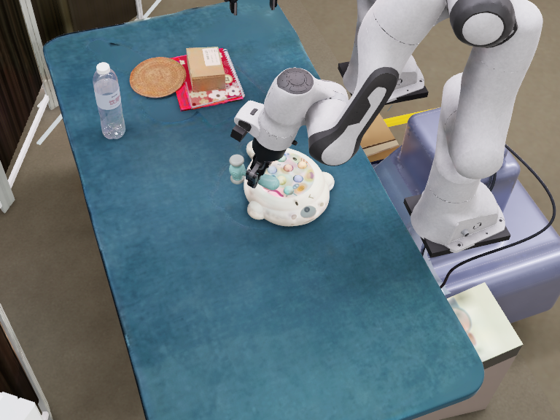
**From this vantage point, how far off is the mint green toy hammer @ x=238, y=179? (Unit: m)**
1.82

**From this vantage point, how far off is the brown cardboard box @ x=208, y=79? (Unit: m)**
2.09

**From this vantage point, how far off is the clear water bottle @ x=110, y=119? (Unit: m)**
1.96

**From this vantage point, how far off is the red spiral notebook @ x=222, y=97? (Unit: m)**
2.11

